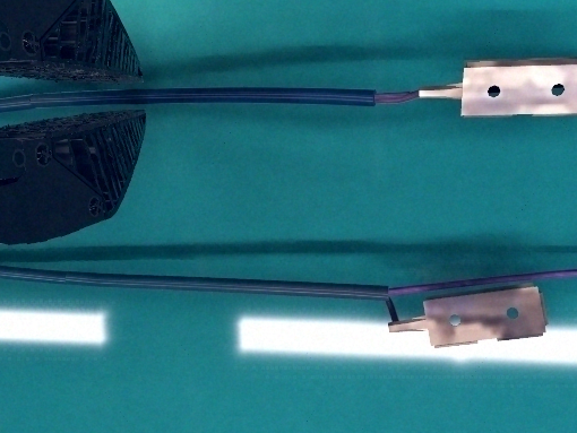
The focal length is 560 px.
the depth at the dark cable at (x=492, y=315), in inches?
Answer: Approximately 6.9 in.
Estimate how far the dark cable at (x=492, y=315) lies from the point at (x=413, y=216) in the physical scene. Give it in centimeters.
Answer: Approximately 4.5 cm.
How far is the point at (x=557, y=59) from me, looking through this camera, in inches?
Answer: Around 5.9 in.
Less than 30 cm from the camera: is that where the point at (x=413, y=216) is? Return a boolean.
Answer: true
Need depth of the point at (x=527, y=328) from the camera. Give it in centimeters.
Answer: About 17.3 cm.
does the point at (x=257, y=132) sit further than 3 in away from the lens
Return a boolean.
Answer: true
